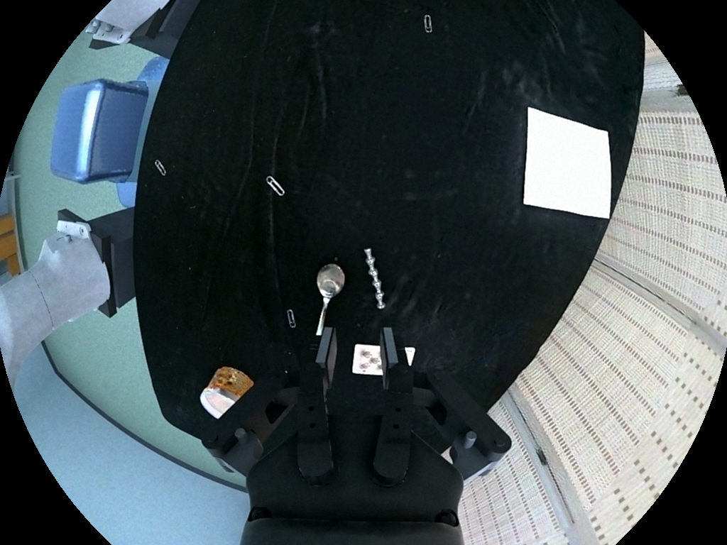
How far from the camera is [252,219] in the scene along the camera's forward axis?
0.283 metres

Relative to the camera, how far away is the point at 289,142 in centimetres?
25.1

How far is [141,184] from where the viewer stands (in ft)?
0.843

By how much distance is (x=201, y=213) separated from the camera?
27.8 centimetres

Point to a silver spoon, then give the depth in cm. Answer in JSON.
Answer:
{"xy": [326, 278], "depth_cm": 30.8}

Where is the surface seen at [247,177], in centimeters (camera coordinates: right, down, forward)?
(-13.6, -11.1, 26.4)

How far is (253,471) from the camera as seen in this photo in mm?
70

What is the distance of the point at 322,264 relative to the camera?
1.001 feet

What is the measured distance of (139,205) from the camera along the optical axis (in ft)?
0.880

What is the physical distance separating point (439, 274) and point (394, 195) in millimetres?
112

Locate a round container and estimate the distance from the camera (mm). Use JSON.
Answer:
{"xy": [240, 386], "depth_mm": 353}

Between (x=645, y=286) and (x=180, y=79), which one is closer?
(x=180, y=79)

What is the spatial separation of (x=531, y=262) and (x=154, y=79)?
1170mm

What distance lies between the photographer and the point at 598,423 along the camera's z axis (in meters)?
0.307

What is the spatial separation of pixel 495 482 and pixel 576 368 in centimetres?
36.2

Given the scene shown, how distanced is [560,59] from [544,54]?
32mm

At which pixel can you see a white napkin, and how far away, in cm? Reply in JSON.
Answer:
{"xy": [585, 187], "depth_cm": 24.3}

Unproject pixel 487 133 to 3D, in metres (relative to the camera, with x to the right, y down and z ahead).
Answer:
(0.145, -0.162, 0.244)

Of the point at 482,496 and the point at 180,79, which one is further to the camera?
the point at 482,496

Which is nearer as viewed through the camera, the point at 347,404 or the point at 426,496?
the point at 426,496
